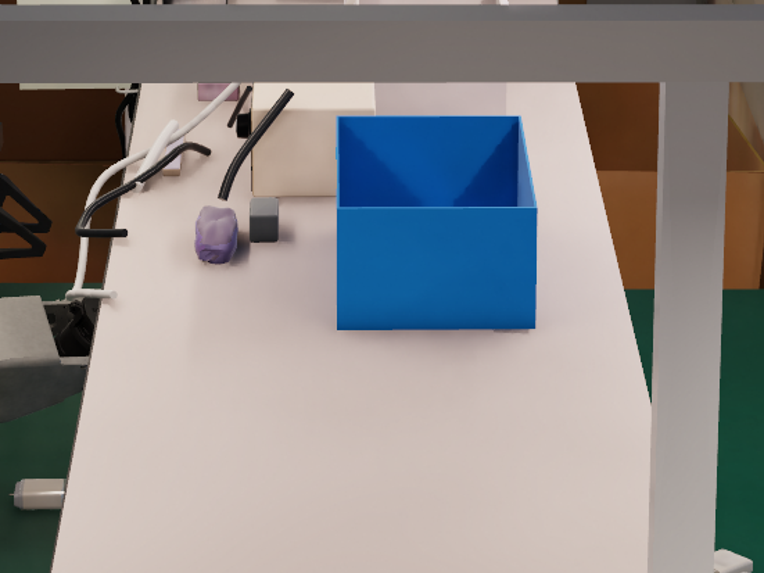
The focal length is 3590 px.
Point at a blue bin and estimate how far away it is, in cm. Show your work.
Position in the image: (452, 204)
Edge pixels: (337, 222), (537, 222)
Size in the image = 537 - 337 = 200 px
Actual size: about 16.0 cm
Depth = focal length * actual size / size in the image = 3590 * 16.0 / 200 = 287.2 cm
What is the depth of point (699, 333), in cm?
173.0
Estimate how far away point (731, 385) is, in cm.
398.7
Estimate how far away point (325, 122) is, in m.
3.195
